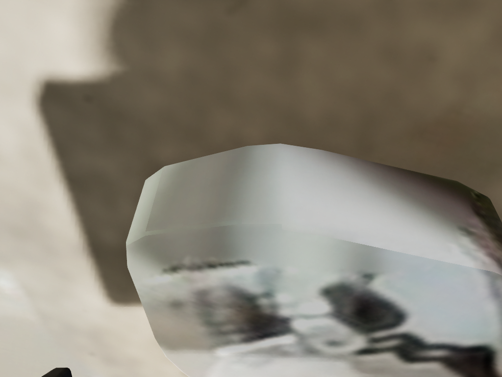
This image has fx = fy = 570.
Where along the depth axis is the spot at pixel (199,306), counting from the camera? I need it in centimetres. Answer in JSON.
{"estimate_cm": 12.4}
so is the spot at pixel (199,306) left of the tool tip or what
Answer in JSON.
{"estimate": true}
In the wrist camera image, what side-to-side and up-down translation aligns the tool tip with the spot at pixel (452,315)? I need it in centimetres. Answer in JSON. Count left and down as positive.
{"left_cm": -3.2, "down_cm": -1.1}
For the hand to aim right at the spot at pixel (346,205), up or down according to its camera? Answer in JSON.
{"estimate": "up"}
